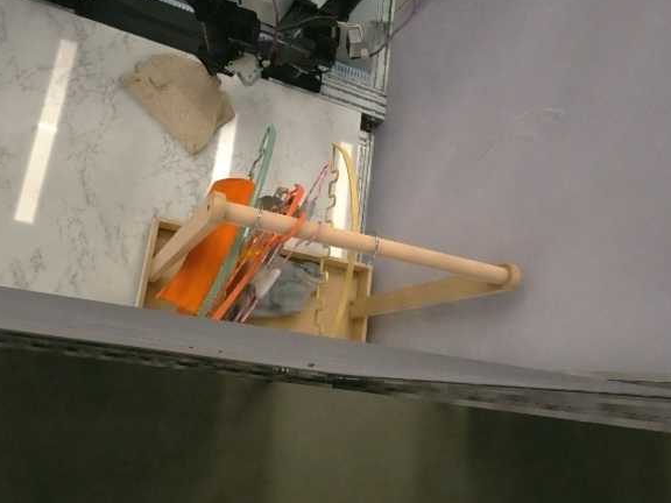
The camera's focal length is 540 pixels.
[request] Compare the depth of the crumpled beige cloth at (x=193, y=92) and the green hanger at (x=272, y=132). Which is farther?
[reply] crumpled beige cloth
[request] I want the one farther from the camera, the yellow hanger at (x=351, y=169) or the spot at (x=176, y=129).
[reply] spot at (x=176, y=129)
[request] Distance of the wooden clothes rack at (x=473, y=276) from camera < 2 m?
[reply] yes
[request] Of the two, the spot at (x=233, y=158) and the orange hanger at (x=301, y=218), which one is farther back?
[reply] spot at (x=233, y=158)
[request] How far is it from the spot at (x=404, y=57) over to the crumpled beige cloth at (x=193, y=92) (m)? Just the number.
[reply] 0.62
